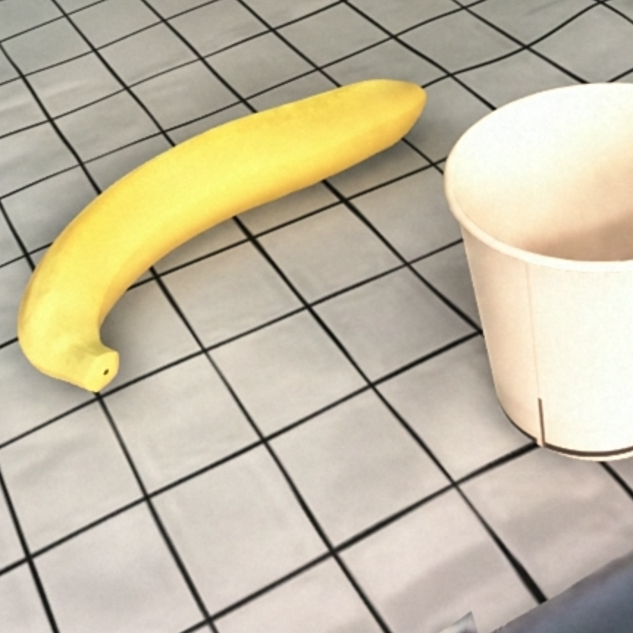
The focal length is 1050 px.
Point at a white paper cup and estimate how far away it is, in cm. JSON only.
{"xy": [548, 199], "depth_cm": 30.0}
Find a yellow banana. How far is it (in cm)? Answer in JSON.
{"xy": [53, 317], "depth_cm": 34.5}
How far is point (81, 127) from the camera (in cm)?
48.1
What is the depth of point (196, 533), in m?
0.301
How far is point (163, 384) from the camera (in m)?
0.346
